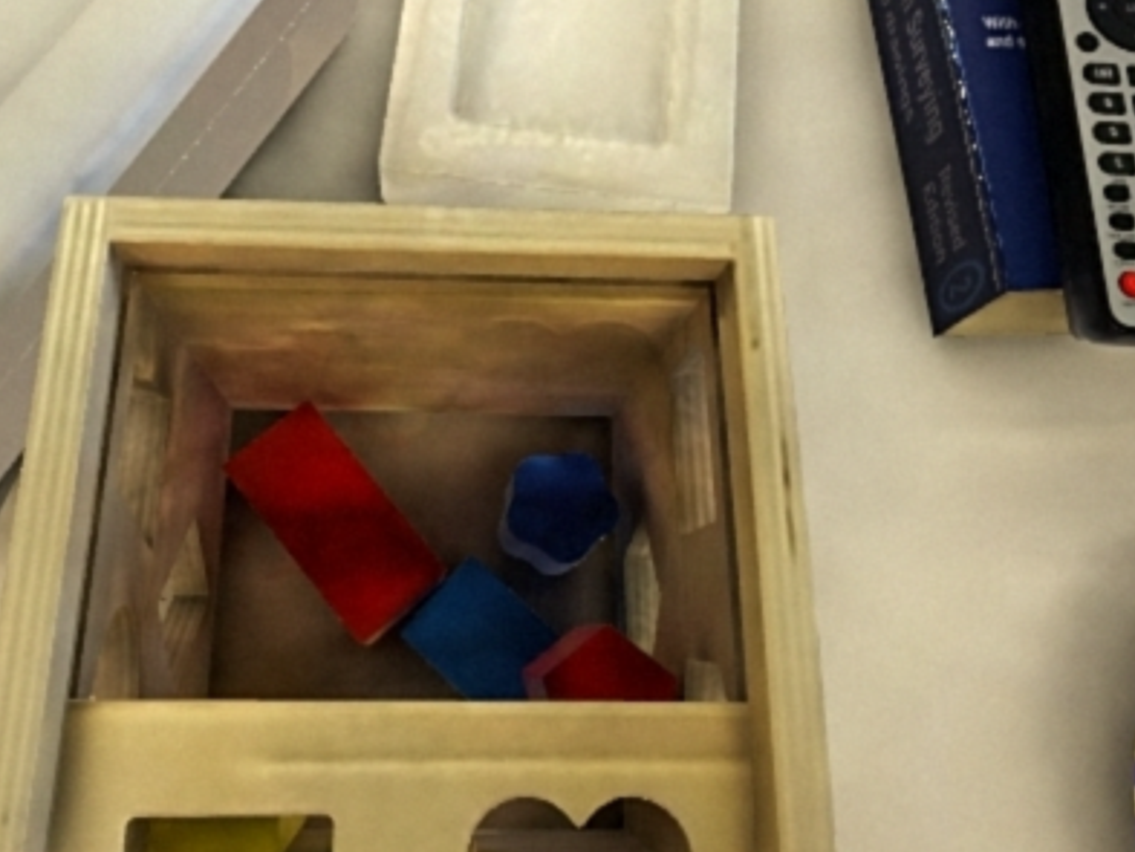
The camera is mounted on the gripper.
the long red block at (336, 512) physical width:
3 cm
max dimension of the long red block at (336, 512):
6 cm
